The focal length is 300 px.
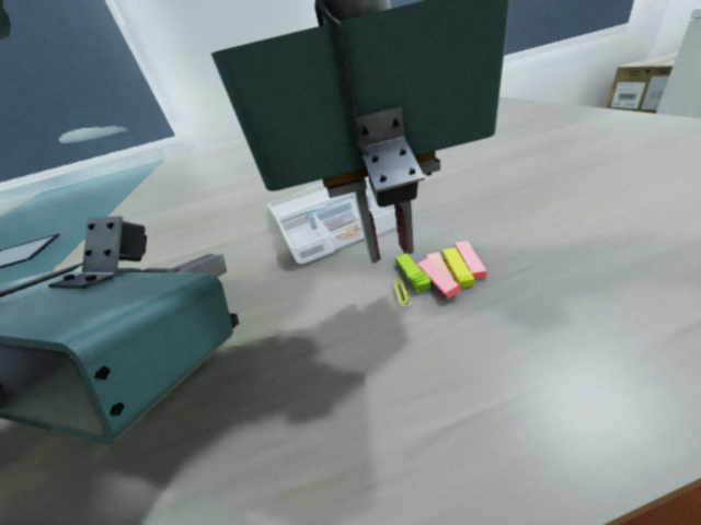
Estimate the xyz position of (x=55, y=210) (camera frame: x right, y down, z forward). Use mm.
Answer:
(-750, -132, 756)

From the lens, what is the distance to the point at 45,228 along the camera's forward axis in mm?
649

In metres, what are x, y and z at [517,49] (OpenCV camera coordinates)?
(0.648, -0.827, 1.154)

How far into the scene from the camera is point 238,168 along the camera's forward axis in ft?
2.419

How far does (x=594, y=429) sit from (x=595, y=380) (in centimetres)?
3.2

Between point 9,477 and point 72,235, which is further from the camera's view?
point 72,235

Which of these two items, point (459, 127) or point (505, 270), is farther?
point (505, 270)

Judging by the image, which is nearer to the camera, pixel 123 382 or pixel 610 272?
pixel 123 382

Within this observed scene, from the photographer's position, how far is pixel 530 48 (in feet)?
3.823

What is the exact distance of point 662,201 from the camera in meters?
0.304

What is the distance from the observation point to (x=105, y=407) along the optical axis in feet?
0.355

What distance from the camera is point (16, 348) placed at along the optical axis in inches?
4.37

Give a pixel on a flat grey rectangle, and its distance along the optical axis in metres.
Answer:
(18, 253), 0.544 metres

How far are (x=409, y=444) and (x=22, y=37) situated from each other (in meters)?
1.313

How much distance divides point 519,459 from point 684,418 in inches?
3.47

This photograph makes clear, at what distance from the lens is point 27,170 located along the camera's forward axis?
946mm

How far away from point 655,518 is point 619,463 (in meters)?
0.851

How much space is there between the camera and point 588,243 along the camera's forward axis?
0.275 m
